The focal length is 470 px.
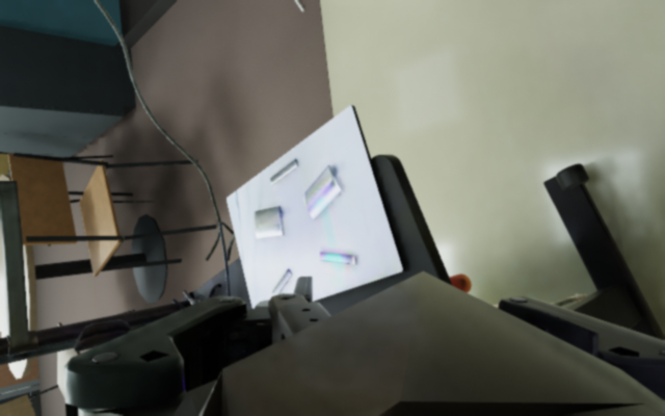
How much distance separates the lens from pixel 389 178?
501 mm

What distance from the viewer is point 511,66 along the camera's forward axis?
118.0cm

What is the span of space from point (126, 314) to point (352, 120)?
1.688 feet

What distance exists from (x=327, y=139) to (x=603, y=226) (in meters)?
0.745

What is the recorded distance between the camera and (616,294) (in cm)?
93.0

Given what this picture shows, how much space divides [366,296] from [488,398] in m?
0.510

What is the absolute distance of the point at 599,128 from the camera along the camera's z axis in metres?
1.040

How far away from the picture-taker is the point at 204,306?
0.139 metres

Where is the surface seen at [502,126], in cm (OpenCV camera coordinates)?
(43.7, -21.0, 120.5)

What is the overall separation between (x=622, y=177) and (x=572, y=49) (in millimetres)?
314

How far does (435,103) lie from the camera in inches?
53.10

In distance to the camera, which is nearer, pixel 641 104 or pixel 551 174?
pixel 641 104

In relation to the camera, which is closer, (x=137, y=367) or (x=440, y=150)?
(x=137, y=367)

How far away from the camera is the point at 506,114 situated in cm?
119.5

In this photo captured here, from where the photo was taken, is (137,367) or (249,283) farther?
(249,283)

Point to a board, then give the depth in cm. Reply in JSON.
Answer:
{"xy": [288, 216], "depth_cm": 62.1}

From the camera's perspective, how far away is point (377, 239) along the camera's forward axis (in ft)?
1.669

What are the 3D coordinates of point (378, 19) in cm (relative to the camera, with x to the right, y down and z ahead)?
(14.7, -60.0, 149.1)
